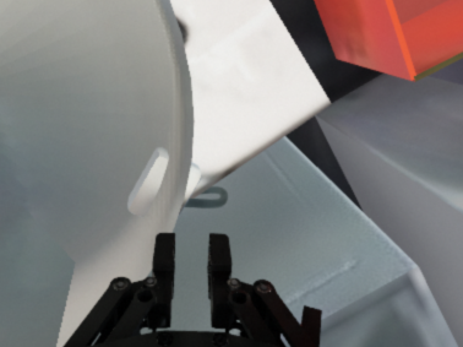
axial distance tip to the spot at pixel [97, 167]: 7.9 centimeters.
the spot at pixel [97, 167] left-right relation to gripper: Left.
